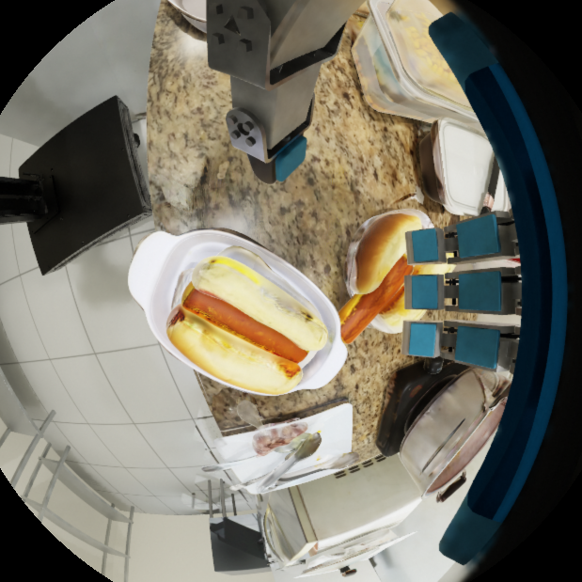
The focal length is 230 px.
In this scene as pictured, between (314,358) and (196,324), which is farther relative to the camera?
(314,358)

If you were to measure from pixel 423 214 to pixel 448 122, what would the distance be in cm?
14.0

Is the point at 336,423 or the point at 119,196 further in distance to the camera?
the point at 119,196

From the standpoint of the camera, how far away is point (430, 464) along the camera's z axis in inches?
9.15

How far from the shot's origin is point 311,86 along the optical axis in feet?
0.212

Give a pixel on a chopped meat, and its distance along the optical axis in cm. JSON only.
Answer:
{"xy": [272, 439], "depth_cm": 29.5}

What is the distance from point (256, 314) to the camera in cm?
19.6

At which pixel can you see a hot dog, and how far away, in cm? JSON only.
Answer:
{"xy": [361, 276], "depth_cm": 23.3}

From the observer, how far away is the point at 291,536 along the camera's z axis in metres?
0.392

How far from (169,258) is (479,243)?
23.2 cm

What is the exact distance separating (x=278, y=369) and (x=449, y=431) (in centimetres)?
26.4

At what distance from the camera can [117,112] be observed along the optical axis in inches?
19.64

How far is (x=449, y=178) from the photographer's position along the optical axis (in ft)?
0.747

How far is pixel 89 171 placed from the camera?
21.13 inches

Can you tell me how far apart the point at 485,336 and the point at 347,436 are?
349 mm

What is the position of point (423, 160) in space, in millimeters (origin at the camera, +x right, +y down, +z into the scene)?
(181, -179, 251)

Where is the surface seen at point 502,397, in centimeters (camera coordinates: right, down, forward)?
(27.1, 13.6, 19.1)

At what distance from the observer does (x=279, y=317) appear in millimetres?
199

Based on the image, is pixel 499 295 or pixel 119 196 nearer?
pixel 499 295
